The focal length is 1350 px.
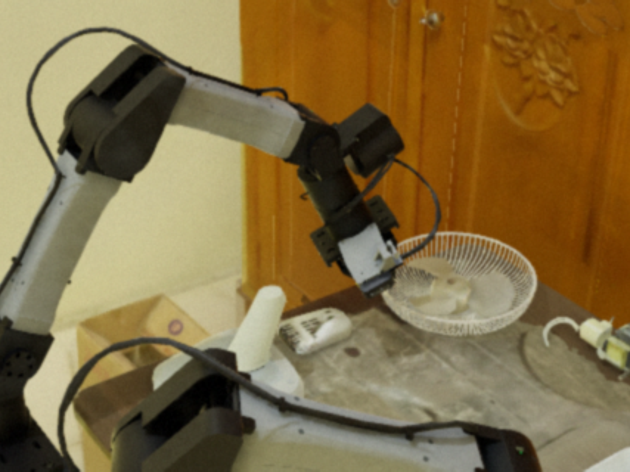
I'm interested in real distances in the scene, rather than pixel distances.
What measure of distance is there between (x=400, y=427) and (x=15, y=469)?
66.6cm

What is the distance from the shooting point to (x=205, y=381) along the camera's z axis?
941 mm

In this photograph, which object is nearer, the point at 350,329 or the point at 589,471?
the point at 589,471

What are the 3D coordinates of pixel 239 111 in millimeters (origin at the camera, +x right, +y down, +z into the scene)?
(-82, -135, 1472)

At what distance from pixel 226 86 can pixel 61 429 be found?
0.591m

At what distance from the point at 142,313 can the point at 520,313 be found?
894mm

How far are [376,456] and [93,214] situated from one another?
24.07 inches

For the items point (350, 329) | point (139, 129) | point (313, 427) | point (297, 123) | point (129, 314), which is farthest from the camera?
point (129, 314)

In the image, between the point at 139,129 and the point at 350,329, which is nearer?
the point at 139,129

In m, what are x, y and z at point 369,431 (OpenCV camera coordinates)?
(0.037, 0.134, 0.928)

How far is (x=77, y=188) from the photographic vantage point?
1.405 metres

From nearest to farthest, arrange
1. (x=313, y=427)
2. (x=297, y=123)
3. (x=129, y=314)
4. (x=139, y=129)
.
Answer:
(x=313, y=427)
(x=139, y=129)
(x=297, y=123)
(x=129, y=314)

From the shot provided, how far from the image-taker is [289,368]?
1.600 meters

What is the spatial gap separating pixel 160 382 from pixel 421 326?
1.101ft

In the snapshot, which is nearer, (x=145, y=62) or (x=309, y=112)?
(x=145, y=62)

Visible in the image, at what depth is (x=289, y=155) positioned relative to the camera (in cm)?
152.9

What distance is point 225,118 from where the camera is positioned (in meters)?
1.465

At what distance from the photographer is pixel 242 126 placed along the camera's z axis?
1.483 metres

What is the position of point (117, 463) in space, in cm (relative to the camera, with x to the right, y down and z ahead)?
(-13.6, 15.6, 93.0)

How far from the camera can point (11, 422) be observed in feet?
4.910

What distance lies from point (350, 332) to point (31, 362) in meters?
0.433

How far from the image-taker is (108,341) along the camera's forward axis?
2.369 meters

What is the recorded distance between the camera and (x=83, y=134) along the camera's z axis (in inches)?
55.24
